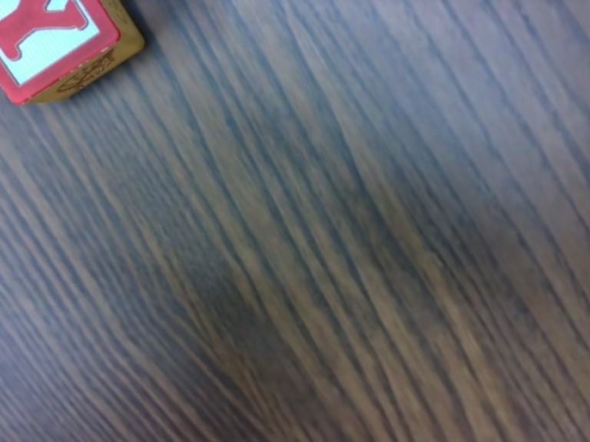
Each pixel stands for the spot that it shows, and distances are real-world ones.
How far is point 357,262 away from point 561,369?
75 millimetres

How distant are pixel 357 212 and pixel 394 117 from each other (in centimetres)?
2.9

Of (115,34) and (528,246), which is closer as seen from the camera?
(115,34)

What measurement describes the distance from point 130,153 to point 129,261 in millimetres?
32

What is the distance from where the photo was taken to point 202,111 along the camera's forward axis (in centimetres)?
16.4

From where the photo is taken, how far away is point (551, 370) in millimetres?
189

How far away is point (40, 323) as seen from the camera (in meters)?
0.175

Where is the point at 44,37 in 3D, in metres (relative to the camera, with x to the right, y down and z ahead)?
(-0.056, -0.041, 0.129)

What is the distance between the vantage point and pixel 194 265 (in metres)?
0.174

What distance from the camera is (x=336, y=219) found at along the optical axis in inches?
6.83

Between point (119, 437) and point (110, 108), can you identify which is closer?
point (110, 108)

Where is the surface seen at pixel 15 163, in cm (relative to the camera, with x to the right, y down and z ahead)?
(-7.9, -1.6, 16.4)

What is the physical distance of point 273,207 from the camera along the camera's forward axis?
6.75 inches

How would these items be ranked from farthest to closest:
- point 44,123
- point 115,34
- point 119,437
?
point 119,437 → point 44,123 → point 115,34

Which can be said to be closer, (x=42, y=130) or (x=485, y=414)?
(x=42, y=130)

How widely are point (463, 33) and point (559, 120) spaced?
0.038 meters

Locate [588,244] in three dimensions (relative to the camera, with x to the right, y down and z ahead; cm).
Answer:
(8.8, 0.7, 18.0)

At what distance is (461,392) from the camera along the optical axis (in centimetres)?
18.9

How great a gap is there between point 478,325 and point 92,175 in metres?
0.125

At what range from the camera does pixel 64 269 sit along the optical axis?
6.77 inches

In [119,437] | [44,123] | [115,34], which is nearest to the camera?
[115,34]

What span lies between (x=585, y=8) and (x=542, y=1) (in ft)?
0.039

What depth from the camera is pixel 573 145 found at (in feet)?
0.566
